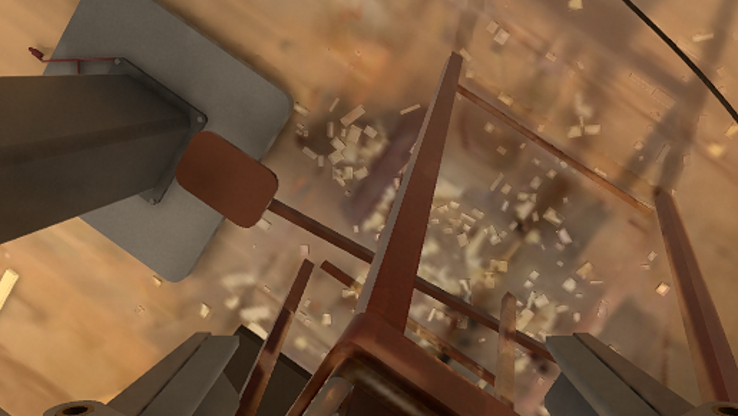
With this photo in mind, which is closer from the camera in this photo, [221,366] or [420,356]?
[221,366]

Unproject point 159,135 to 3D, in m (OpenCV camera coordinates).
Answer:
(-0.335, -0.116, 1.105)

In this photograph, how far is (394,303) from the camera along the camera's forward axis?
0.347 metres

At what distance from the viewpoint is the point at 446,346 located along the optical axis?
4.021 feet

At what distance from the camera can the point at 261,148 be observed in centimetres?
120.8

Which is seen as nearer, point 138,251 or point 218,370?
point 218,370

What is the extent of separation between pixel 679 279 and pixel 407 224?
0.448 meters

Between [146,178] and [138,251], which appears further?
[138,251]

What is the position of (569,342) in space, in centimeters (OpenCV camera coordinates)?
(5.2, 3.5, 17.9)

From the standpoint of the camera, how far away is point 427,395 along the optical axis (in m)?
0.271

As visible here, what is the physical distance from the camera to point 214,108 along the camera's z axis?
1.209 m

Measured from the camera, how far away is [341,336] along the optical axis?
0.282m

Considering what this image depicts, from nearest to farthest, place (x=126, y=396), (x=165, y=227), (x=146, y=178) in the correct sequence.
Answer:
(x=126, y=396) → (x=146, y=178) → (x=165, y=227)

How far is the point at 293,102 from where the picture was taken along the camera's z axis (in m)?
1.207

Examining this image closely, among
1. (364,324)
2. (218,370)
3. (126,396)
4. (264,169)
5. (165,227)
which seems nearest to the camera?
(126,396)

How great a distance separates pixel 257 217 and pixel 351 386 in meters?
0.645

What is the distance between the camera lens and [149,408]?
134 millimetres

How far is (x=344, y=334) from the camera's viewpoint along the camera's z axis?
0.282 metres

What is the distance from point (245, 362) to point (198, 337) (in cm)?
117.9

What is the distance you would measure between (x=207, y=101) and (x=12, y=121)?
1.382 feet

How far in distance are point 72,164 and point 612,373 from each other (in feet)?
2.847

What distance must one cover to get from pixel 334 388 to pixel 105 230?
114.3 cm

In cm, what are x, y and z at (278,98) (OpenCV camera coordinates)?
(-15.5, -18.9, 118.4)
